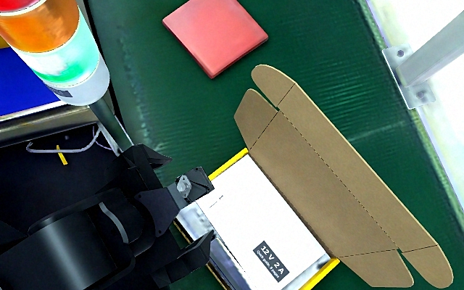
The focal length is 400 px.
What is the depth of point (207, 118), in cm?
62.2
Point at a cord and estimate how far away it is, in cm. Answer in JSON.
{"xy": [89, 145], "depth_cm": 54.8}
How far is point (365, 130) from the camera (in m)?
0.645
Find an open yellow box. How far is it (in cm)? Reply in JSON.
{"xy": [341, 180], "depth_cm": 41.1}
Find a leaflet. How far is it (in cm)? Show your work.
Location: (275, 258)
Edges: (216, 177), (296, 276)
Span in pixels = sqrt((296 - 216)^2 + (276 - 177)^2) = 127 px
Physical span ≈ 17.2 cm
Depth = focal length * physical span / span in pixels = 400 * 17.2 / 127 = 54.2 cm
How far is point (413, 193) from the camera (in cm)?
62.5
